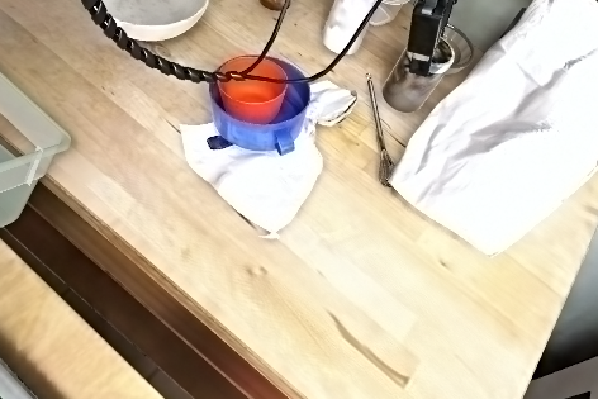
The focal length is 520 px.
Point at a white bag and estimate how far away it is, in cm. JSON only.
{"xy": [515, 160], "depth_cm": 49.4}
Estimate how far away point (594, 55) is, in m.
0.521
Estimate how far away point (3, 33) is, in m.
0.571
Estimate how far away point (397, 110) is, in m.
0.647
